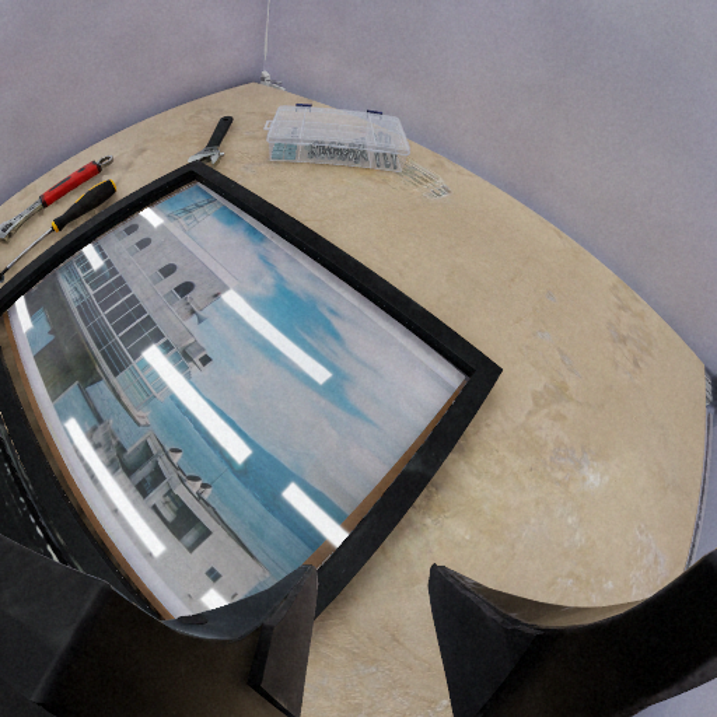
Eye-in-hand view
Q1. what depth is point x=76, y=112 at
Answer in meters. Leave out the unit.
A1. 0.371

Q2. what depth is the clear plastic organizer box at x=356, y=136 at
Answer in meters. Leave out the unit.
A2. 0.431

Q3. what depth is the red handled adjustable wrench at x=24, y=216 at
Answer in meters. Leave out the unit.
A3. 0.314

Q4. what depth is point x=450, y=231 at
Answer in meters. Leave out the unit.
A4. 0.413

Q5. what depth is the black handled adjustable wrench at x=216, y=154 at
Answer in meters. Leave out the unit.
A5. 0.416

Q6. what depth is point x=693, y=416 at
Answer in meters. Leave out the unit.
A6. 0.343

